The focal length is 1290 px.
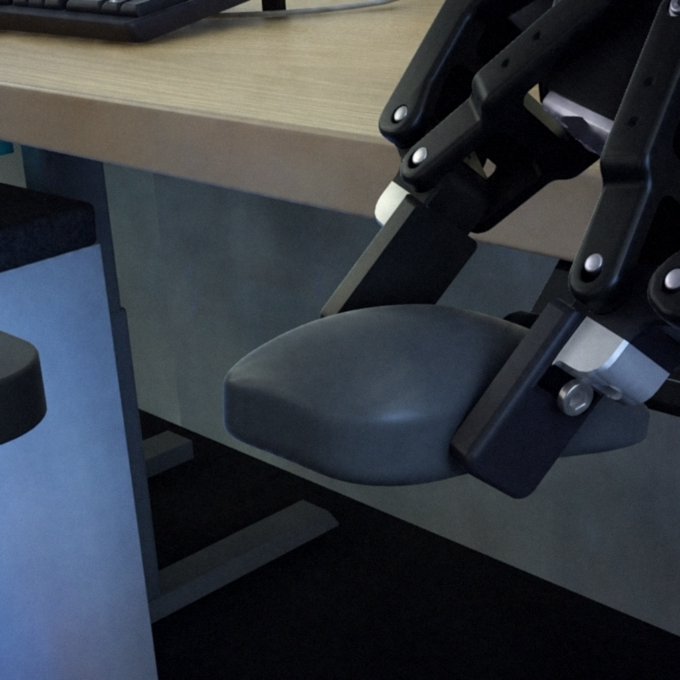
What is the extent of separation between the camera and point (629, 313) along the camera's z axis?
240mm

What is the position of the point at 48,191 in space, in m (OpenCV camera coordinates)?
(-0.294, -0.149, 1.297)

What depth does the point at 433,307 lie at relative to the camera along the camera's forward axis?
278 millimetres

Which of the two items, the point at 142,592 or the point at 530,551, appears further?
the point at 530,551

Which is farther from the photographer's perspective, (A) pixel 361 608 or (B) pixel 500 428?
(A) pixel 361 608

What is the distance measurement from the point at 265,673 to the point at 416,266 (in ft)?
3.866

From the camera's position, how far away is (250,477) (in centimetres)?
186.6

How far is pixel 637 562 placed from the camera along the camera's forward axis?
144.5 centimetres

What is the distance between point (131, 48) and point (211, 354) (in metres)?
1.249

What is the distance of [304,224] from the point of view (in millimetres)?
1692

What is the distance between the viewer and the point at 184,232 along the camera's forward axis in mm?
1890

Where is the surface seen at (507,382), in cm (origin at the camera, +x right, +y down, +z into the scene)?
(3.2, 0.8, 25.0)

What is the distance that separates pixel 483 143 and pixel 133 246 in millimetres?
1736

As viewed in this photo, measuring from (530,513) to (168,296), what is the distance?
705 mm

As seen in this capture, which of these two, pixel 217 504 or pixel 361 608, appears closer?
pixel 361 608

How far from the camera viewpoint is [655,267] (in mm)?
240

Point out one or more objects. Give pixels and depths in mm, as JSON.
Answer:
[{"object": "mouse", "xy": [416, 365], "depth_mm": 253}]

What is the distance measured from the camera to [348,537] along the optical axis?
5.523 feet
